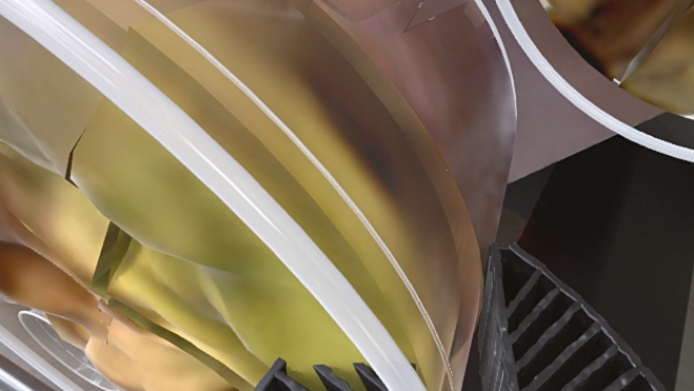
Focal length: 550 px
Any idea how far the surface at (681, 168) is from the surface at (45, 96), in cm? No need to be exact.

The distance is about 78 cm.

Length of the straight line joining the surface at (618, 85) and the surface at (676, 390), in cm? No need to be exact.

156 cm

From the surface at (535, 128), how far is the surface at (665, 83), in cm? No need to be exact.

approx 13 cm

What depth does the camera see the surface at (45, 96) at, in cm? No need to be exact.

Estimated at 7 cm.

